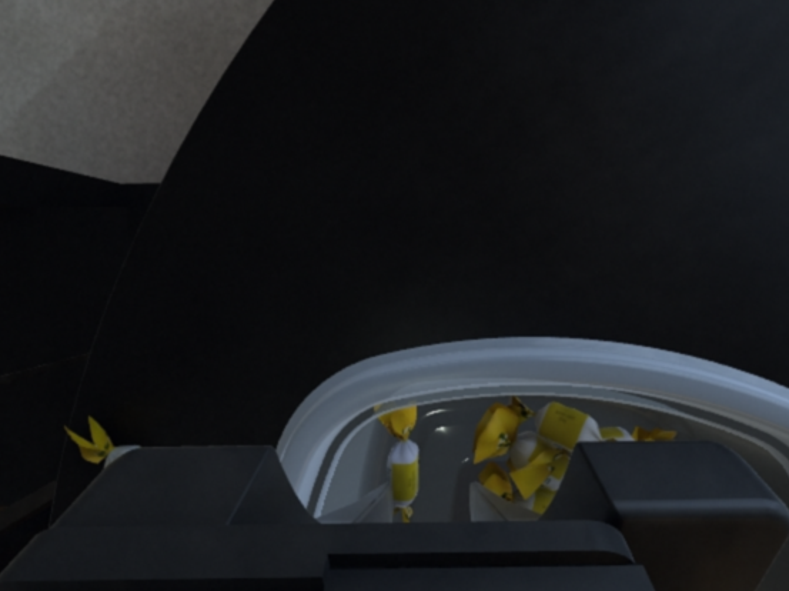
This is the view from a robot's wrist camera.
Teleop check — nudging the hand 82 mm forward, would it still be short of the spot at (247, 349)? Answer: no
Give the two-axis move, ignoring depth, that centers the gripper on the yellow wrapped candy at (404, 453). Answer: Roughly 10 mm to the left and 14 mm up.
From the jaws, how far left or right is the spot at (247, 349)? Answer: That's 76 mm to the left.
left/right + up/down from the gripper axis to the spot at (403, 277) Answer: Aligning the claw with the spot at (403, 277) in the tool frame takes 11 mm to the left and 72 mm up.
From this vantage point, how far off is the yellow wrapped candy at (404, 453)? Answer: The yellow wrapped candy at (404, 453) sits about 151 mm away.
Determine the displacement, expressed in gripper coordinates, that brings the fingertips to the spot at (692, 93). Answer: Measured from the fingertips in the end effector's frame, the spot at (692, 93) lies 98 mm to the right, 137 mm up and 61 mm forward.
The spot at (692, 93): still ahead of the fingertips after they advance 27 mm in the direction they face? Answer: yes
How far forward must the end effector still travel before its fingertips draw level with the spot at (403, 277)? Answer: About 42 mm, forward only.
